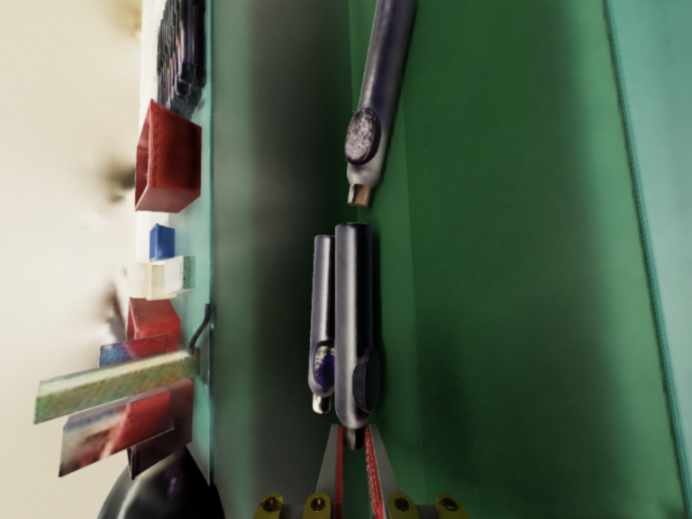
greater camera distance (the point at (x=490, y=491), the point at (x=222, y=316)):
the point at (x=222, y=316)
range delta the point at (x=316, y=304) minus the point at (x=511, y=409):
0.066 m
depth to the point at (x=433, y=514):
0.091 m
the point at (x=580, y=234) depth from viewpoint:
0.102 m
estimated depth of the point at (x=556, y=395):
0.106 m
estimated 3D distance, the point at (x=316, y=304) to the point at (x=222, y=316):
0.295 m
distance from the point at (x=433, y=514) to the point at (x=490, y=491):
0.059 m
